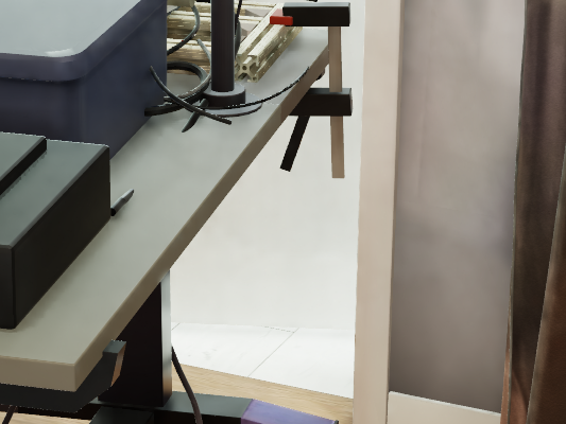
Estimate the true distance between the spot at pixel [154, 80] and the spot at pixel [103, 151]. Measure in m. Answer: 0.35
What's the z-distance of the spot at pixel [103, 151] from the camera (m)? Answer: 2.57
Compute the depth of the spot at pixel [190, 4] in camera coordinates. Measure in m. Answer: 3.18
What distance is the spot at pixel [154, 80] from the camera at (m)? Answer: 2.91
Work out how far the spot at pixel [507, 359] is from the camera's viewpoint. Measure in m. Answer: 3.57
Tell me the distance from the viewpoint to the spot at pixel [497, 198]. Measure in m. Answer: 3.53
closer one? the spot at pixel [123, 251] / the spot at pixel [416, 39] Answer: spot at pixel [123, 251]
